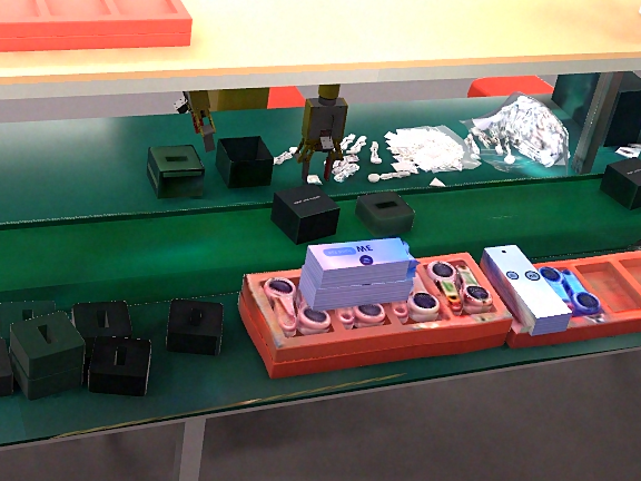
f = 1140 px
Operator: If I drew a straight line from the pink handheld gadget at column 280, row 293 to the spot at column 260, row 102, how long would it be, in m? No need to be exact. Format: JSON
Robot: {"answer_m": 0.9}
Operator: How far from the green slotted block at column 53, row 354 is the black box at column 316, row 218, in m? No need to be exact. Format: JSON
Robot: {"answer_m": 0.7}
Operator: What's the camera's distance to the spot at column 260, row 102, in m? No need to be exact. Format: JSON
Robot: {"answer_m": 3.0}
Operator: How far are the spot at column 400, row 342 and the spot at column 373, row 469 from each other, in m? No need to be exact. Format: JSON
Robot: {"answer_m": 0.9}
Operator: What's the camera depth reading for the green slotted block at column 53, row 354, in m? No need to be exact. Format: JSON
Robot: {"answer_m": 2.0}
Operator: Is the spot at column 252, row 370 less than 5 meters out from the lens? Format: JSON
Robot: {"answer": true}
Operator: Along the viewing direction, how far away is the black box at column 316, row 218, in m? No need to be exact. Format: JSON
Robot: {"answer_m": 2.5}
Operator: Which is the more distant of the spot at column 584, row 365 and the pink handheld gadget at column 280, row 293? Format: JSON
Robot: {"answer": "spot at column 584, row 365"}
